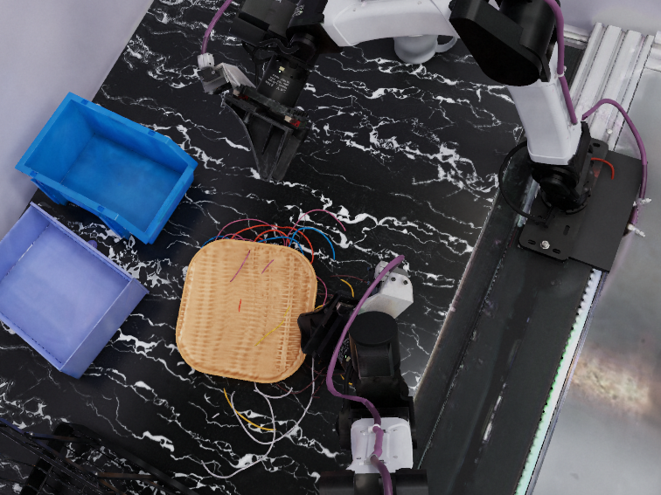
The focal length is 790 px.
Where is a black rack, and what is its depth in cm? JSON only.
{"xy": [50, 456], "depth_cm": 109.9}
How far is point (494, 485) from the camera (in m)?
1.010
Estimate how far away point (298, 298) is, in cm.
115.4
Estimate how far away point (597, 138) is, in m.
1.186
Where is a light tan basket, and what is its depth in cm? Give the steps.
Location: (224, 337)
Edges: (234, 377), (258, 242)
Span in pixels = √((258 - 234)² + (377 - 242)²) = 137 px
True span ≈ 19.9 cm
Distance from the camera = focal length · true span / span in pixels = 790 · 19.9 / 137 = 114.8 cm
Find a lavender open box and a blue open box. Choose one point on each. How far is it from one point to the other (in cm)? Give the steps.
Lavender open box: pixel (46, 264), depth ≈ 127.1 cm
Blue open box: pixel (133, 195), depth ≈ 129.5 cm
Offset across the image ≈ 17.6 cm
Depth offset = 129.5 - 127.1 = 2.4 cm
Distance = √(offset across the image² + depth offset²) = √(17.6² + 2.4²) = 17.8 cm
